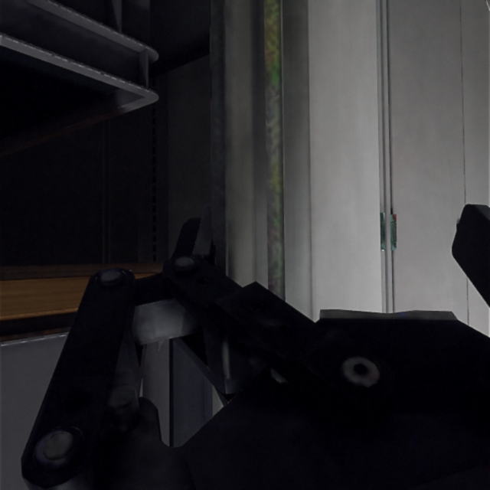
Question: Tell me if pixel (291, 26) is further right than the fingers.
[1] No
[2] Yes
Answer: 1

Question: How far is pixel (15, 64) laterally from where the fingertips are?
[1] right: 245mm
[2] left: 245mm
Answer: 2

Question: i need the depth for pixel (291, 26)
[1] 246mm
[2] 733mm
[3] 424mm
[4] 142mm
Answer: 4

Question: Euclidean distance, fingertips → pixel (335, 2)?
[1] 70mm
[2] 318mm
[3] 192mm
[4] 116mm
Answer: 4

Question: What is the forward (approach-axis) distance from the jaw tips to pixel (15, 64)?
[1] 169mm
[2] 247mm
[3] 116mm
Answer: 2

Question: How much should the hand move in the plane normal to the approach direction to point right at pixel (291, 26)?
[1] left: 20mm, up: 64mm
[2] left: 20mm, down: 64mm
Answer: 1

